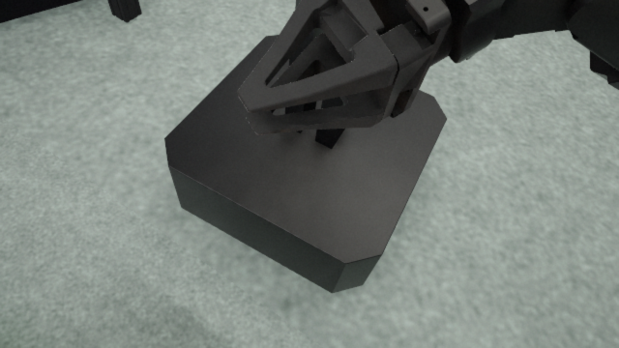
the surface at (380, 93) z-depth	24.8 cm
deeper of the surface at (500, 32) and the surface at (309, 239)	the surface at (309, 239)
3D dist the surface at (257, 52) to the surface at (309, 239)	62.2 cm
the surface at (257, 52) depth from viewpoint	126.7 cm
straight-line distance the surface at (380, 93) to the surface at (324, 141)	83.9 cm
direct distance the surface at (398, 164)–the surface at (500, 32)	82.4 cm
